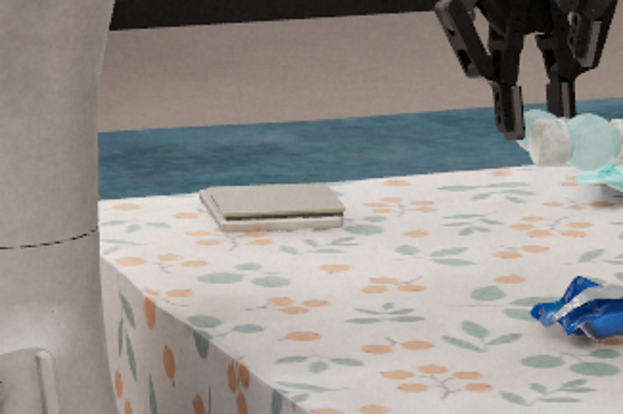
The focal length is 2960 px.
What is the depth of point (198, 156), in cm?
262.4
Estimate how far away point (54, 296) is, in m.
1.647
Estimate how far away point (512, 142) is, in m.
2.691
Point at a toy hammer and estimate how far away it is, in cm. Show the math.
Location: (581, 135)
Endpoints: (579, 170), (583, 115)
Apparent size = sqrt((583 - 579)^2 + (170 - 115)^2) = 55 px
Physical size: about 3.7 cm
Distance = focal length * physical size / apparent size = 2960 * 3.7 / 55 = 199.1 cm
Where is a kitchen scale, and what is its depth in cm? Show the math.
Location: (246, 202)
Endpoints: (207, 210), (342, 205)
Apparent size = sqrt((342 - 207)^2 + (210 - 205)^2) = 135 px
Physical size: about 11.2 cm
Distance = focal length * physical size / apparent size = 2960 * 11.2 / 135 = 245.6 cm
